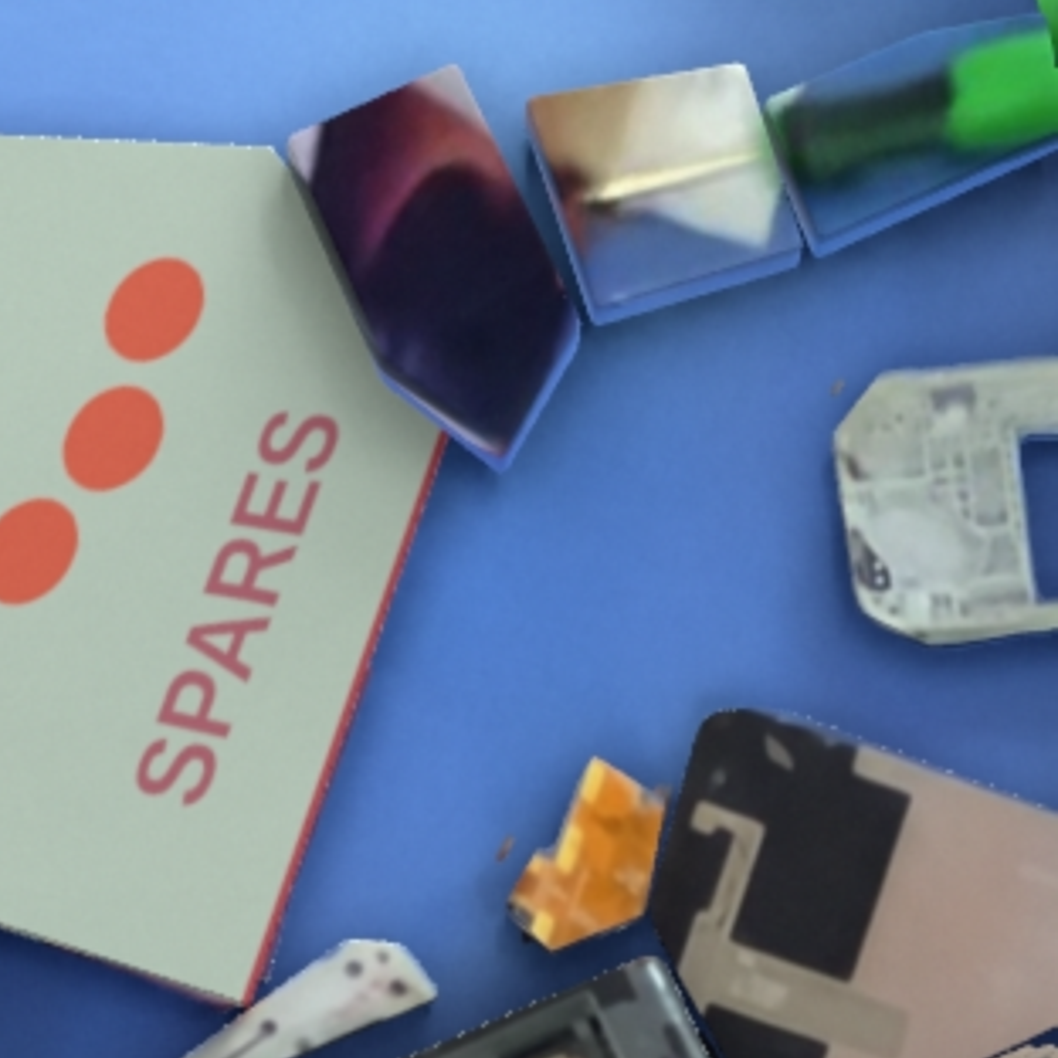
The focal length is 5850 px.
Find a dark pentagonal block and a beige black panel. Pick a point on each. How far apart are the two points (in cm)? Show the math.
Dark pentagonal block: pixel (466, 286), depth ≈ 110.8 cm
Beige black panel: pixel (859, 954), depth ≈ 108.3 cm
Offset across the image ≈ 14.3 cm
Depth offset = 110.8 - 108.3 = 2.5 cm
Straight-line distance = √(offset across the image² + depth offset²) = √(14.3² + 2.5²) = 14.5 cm
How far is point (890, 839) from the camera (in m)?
1.09
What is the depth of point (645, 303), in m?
1.11
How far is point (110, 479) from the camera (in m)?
1.12
